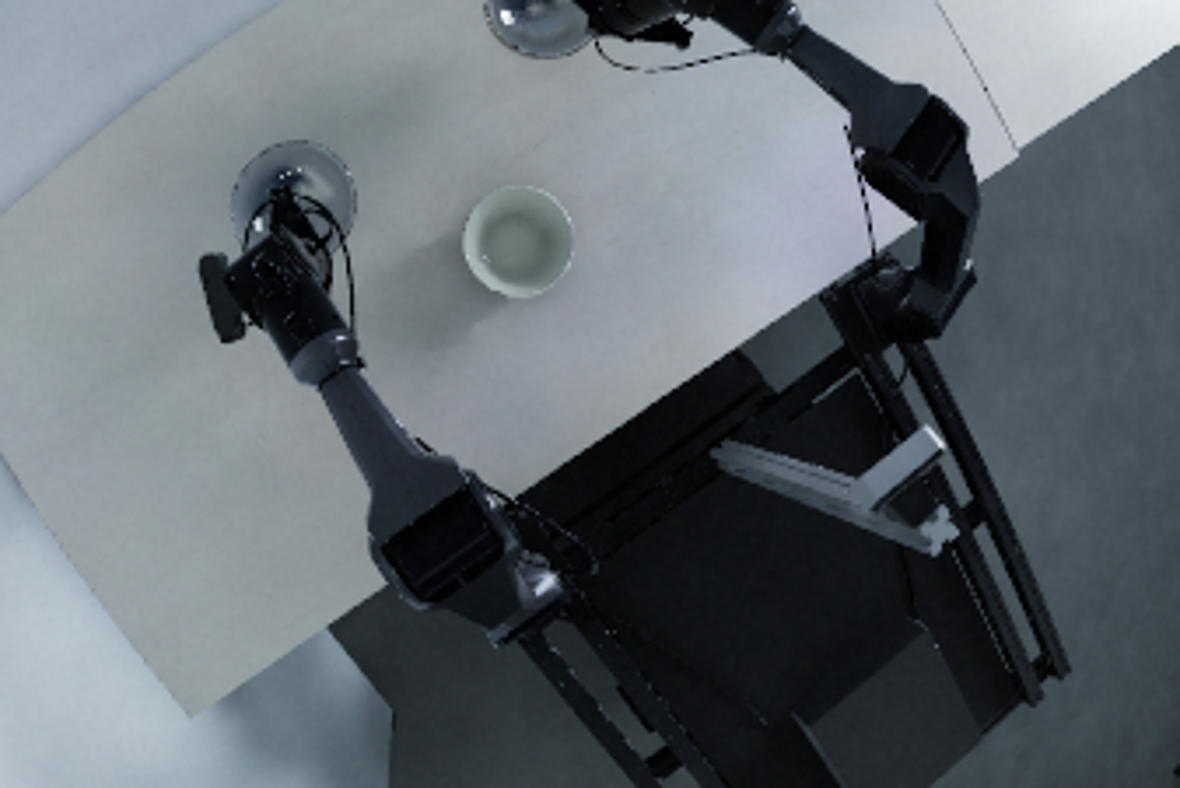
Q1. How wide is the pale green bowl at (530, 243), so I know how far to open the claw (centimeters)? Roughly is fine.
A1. about 13 cm

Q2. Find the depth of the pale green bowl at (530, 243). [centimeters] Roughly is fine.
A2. about 98 cm

